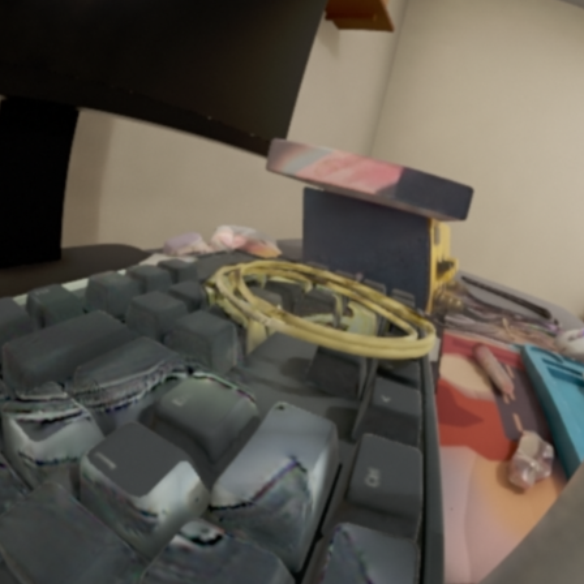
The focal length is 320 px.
Q: Is the flat pinkish-grey box at pixel 394,181 more in the foreground than pixel 224,192? True or false?
A: True.
Q: Is pixel 177,244 more in the foreground than pixel 408,188? True or false?
A: False.
Q: Is pixel 142,320 more in the foreground than pixel 572,177? True or false?
A: True.
Q: Is pixel 202,192 more in the foreground than pixel 463,333? True or false?
A: False.
Q: What is the Euclidean distance between the flat pinkish-grey box at pixel 394,181 and pixel 408,188?
A: 0.9cm.
Q: I'm wondering how far pixel 463,333 is from pixel 224,192.
A: 71.3cm.
